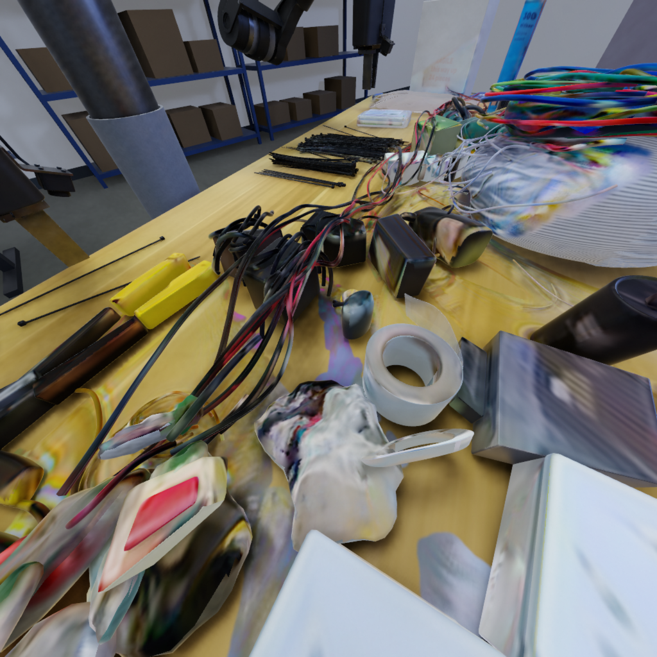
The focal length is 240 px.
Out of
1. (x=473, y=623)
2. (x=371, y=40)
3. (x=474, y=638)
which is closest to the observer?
(x=474, y=638)

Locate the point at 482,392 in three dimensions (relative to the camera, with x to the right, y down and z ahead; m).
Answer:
(0.111, 0.046, 0.171)

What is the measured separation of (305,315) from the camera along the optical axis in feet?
0.826

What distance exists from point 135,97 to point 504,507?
3.131 feet

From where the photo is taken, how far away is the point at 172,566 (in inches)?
4.81

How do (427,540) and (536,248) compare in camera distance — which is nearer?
(427,540)

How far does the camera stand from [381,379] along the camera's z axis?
156 millimetres

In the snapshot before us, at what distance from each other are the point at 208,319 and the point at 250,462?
0.156 meters

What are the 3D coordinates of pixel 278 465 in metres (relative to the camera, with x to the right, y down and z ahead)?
(-0.034, 0.092, 0.160)

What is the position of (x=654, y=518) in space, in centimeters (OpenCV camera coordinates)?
(14.9, 8.7, 10.8)

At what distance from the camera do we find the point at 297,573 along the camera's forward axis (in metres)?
0.100

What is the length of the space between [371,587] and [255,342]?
0.447 feet

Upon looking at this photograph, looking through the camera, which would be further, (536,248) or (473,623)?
(536,248)

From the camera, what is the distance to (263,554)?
0.453 ft

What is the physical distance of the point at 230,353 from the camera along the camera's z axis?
0.562ft

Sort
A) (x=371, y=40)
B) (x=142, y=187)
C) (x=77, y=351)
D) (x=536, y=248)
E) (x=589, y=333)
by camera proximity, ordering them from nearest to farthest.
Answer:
(x=589, y=333), (x=77, y=351), (x=536, y=248), (x=371, y=40), (x=142, y=187)

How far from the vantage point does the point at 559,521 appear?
10.9cm

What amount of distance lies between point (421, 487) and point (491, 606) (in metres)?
0.054

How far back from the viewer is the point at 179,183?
69.6cm

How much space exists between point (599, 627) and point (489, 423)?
0.083m

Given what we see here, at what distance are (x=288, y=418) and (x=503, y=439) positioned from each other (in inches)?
5.25

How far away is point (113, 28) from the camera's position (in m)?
0.494
